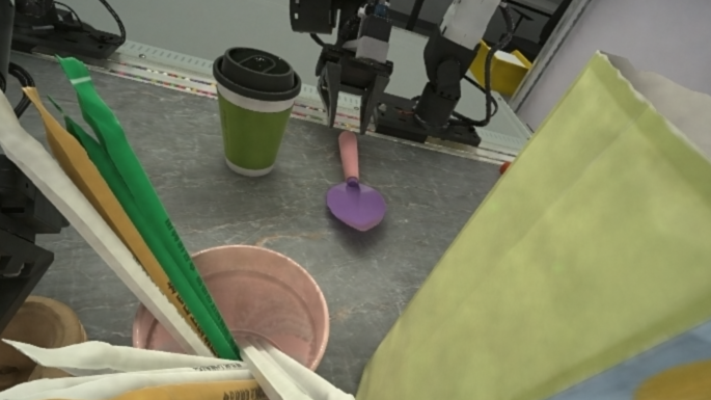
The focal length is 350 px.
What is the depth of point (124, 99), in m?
0.463
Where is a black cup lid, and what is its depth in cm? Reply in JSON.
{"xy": [249, 75], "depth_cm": 33.4}
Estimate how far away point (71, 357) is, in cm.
9.2
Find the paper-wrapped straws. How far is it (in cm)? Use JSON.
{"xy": [90, 223], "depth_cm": 13.9}
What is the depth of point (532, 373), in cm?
8.2
